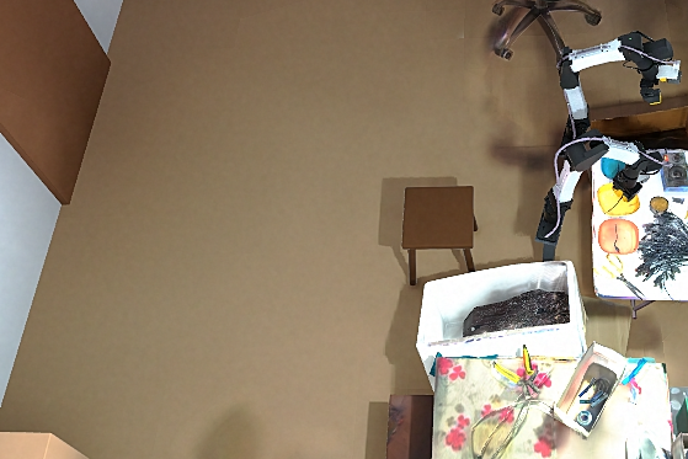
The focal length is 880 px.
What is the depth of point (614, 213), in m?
3.185
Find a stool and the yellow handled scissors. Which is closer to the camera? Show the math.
Stool: at (449, 211), depth ≈ 349.2 cm
Yellow handled scissors: at (619, 270), depth ≈ 306.0 cm
Comparison: 306.0 < 349.2
Closer to the camera: yellow handled scissors
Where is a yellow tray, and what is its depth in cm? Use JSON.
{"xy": [608, 197], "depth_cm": 322.4}
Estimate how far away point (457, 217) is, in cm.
347.3
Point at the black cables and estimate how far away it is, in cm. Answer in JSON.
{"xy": [517, 300], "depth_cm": 329.4}
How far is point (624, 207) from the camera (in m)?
3.195
